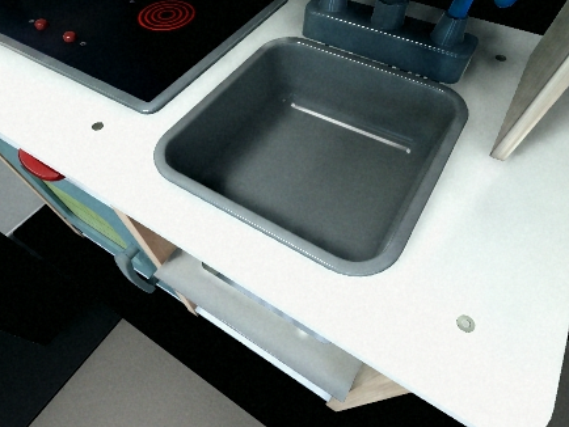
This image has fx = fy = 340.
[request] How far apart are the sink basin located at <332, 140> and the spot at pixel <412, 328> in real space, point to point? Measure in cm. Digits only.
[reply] 18.4
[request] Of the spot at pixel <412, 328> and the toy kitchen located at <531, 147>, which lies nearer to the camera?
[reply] spot at pixel <412, 328>
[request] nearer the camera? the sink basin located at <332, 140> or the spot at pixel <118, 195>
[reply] spot at pixel <118, 195>
